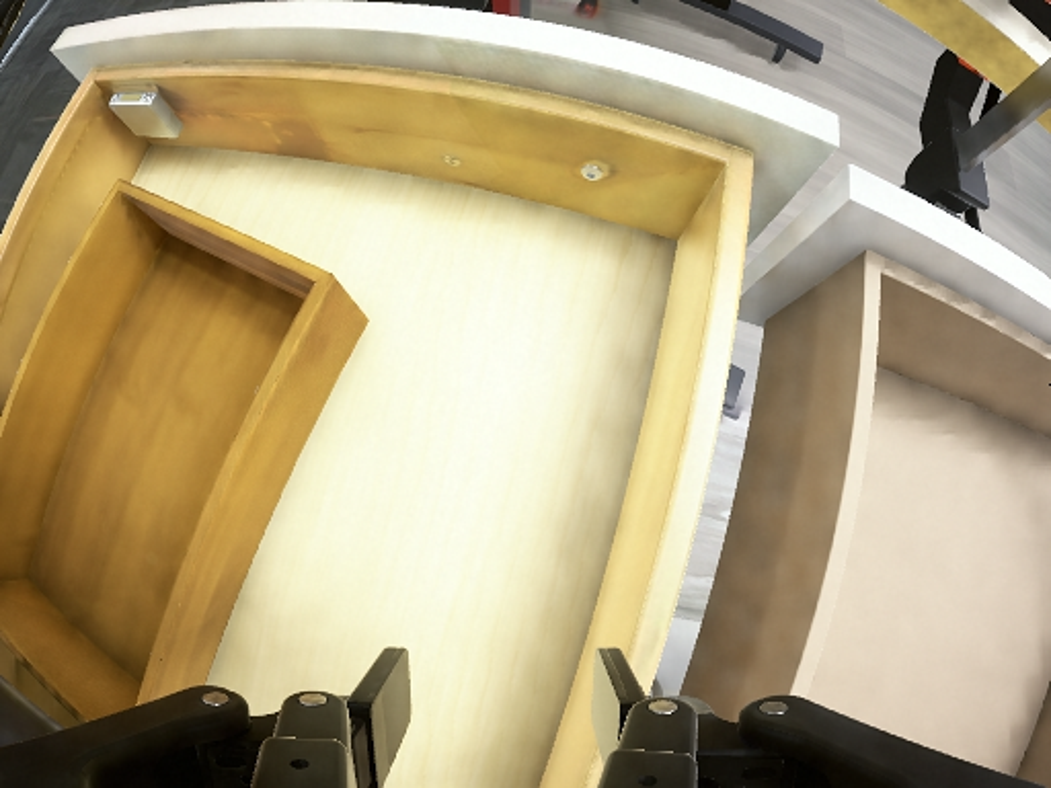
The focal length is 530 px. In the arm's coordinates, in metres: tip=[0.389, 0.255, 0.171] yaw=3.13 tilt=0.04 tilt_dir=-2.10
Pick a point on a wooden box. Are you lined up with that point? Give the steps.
Wooden box: pixel (130, 403)
Going straight down, the gripper lands at: (507, 590)
Offset right in the picture ≈ -0.216 m
Offset up in the picture ≈ 0.088 m
Picture right, in the arm's axes = (cos(yaw), sin(yaw)) = (cos(3.13), sin(3.13)) = (-1.000, 0.012)
Picture up, in the arm's axes = (-sin(yaw), cos(yaw)) = (-0.012, -1.000)
Move = offset right × picture right + offset up × picture up = -0.216 × (-1.000, 0.012) + 0.088 × (-0.012, -1.000) = (0.215, -0.091) m
New position = tip + move = (0.389, 0.255) + (0.215, -0.091) = (0.604, 0.164) m
Length of the move = √(0.215² + (-0.091)²) = 0.233 m
Lined up (within 0.02 m)? 0.233 ≥ 0.02, so no
